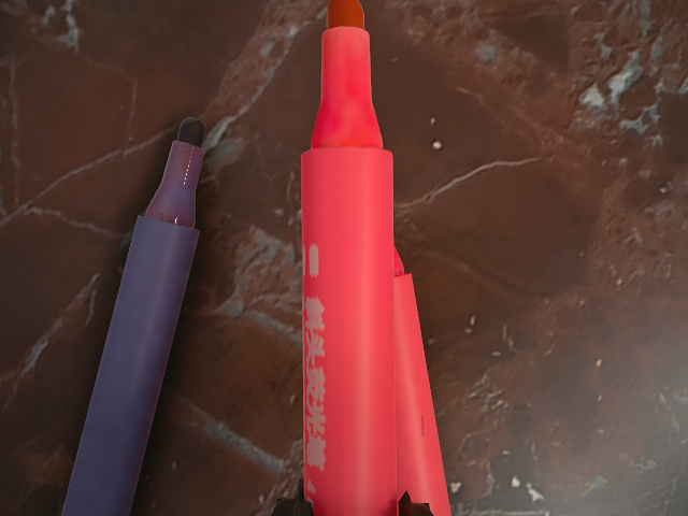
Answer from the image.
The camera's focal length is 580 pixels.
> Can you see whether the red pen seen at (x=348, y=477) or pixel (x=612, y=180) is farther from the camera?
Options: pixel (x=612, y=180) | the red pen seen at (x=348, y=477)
pixel (x=612, y=180)
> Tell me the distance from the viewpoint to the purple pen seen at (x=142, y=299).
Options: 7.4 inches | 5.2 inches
5.2 inches
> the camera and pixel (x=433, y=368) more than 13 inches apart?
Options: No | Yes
No
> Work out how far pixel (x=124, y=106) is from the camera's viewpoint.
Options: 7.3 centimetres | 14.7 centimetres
14.7 centimetres
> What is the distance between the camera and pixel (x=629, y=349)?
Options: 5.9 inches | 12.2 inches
5.9 inches
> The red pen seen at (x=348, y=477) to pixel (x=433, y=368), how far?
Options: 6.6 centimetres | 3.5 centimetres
6.6 centimetres
